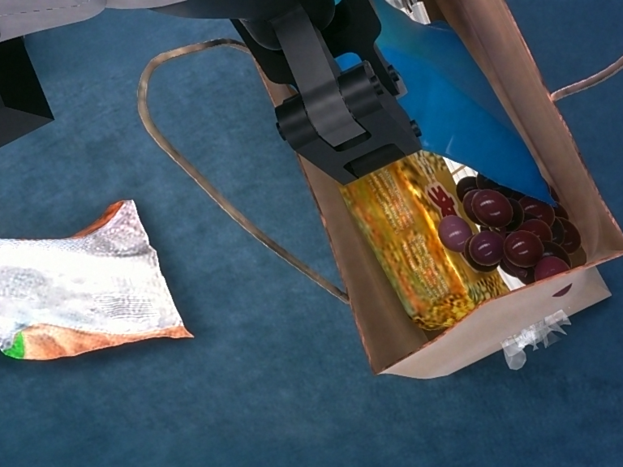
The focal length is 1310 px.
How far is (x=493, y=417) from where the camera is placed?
2.508 feet

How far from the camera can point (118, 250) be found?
77.5 cm

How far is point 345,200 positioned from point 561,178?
126 millimetres

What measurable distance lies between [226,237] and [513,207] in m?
0.205

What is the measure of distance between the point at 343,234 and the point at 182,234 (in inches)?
8.73

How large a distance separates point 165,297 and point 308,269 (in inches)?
10.96

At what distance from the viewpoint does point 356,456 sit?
0.772 metres

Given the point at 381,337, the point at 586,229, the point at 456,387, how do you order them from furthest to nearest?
the point at 456,387 > the point at 586,229 > the point at 381,337

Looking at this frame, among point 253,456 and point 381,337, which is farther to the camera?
point 253,456

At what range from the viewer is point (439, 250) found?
2.222 feet

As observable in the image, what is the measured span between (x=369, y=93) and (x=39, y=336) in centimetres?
49.5

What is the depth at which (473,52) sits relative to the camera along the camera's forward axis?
74.6cm

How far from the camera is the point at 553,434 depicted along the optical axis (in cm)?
76.0

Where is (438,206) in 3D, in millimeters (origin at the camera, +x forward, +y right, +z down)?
(690, 67, -14)

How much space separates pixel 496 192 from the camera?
639 millimetres

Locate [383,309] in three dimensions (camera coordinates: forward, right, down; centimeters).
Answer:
(62.4, 3.4, 3.6)

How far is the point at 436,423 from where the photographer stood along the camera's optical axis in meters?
0.768

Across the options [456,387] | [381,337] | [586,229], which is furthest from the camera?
[456,387]

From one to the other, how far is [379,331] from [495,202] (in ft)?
0.313

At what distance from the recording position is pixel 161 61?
45.7 centimetres

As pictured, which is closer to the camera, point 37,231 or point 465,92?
point 465,92

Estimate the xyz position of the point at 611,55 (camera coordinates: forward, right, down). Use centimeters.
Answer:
(77.3, 17.6, -10.4)

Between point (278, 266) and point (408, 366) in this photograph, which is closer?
point (408, 366)
